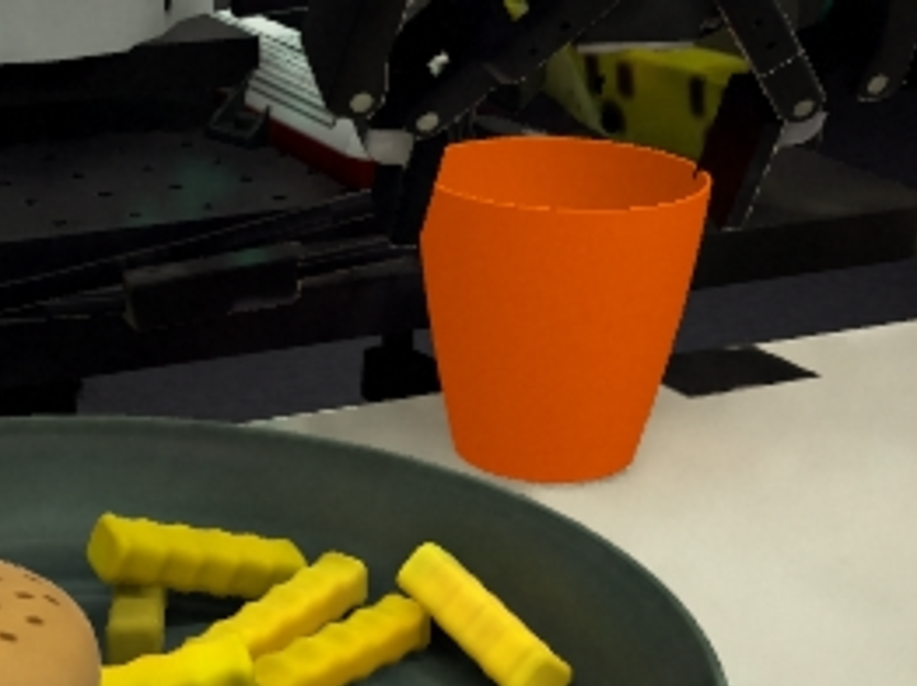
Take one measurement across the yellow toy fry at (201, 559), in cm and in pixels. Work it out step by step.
True size ≈ 4.9 cm
Opposite edges: (88, 546), (297, 571)
Apparent size = √((297 - 88)² + (571 - 546)²) = 210 px
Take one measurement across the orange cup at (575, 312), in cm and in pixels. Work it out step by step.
True size ≈ 6.8 cm
Opposite edges: (423, 274), (675, 337)
Apparent size = √((675 - 423)² + (337 - 274)²) = 260 px
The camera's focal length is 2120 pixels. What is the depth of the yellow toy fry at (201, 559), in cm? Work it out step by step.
Distance from the camera = focal length · true size / apparent size = 2120 · 4.9 / 210 = 49.5 cm
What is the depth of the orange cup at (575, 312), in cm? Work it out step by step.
Distance from the camera = focal length · true size / apparent size = 2120 · 6.8 / 260 = 55.4 cm
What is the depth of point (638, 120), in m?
0.732
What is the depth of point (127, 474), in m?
0.503
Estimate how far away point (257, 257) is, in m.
0.621
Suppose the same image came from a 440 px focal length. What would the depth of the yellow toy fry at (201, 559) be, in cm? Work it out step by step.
Distance from the camera = focal length · true size / apparent size = 440 · 4.9 / 210 = 10.3 cm
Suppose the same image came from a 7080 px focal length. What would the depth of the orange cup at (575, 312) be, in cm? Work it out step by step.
Distance from the camera = focal length · true size / apparent size = 7080 · 6.8 / 260 = 185.2 cm
